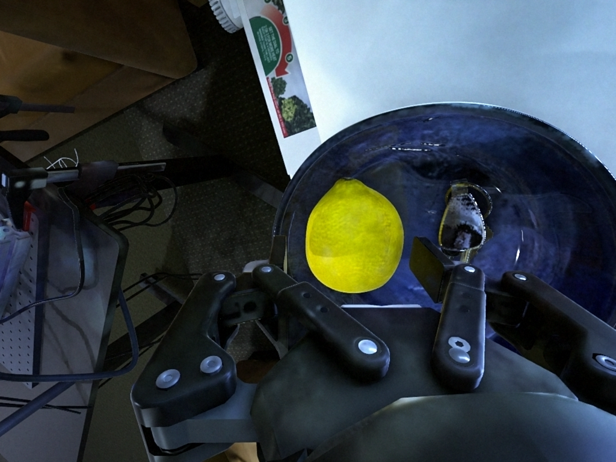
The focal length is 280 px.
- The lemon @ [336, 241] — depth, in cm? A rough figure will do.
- 16 centimetres
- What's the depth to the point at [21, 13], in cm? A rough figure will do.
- 55 centimetres
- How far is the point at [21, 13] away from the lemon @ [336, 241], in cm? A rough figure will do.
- 82 centimetres
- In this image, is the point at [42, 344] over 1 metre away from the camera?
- No
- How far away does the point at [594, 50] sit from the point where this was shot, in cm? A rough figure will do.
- 16 centimetres
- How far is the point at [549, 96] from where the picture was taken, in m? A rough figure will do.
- 0.17 metres
